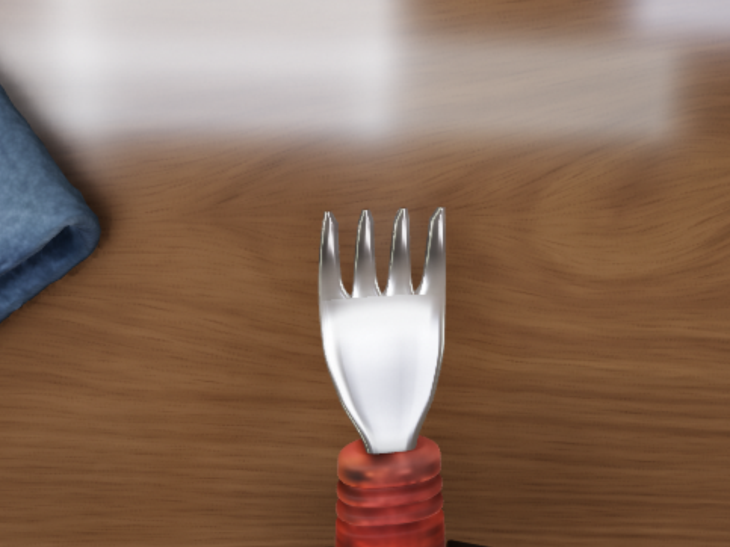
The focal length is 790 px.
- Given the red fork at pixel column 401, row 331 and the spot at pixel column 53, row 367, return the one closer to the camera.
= red fork at pixel column 401, row 331
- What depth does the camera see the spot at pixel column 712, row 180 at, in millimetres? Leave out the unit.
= 195
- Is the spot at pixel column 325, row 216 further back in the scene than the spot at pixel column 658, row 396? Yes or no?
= no
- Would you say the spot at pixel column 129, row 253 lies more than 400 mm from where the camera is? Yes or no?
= no
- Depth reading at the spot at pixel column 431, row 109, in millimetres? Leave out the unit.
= 192
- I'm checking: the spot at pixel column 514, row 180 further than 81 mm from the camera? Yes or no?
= yes
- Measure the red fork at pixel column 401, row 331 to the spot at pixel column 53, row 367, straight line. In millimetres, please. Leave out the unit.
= 105
